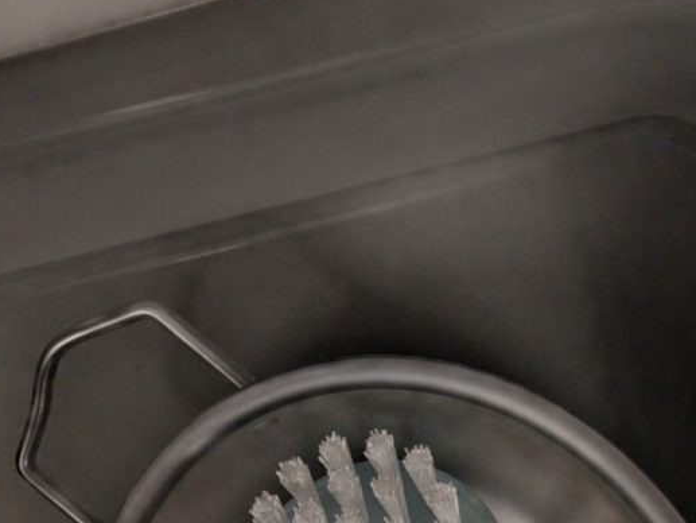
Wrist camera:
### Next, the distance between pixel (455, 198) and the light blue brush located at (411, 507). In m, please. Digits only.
0.050

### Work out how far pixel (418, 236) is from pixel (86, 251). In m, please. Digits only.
0.060

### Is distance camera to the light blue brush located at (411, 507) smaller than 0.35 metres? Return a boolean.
True

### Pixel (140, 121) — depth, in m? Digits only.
0.113

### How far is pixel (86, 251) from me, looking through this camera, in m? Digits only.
0.188

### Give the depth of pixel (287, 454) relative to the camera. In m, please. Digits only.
0.170

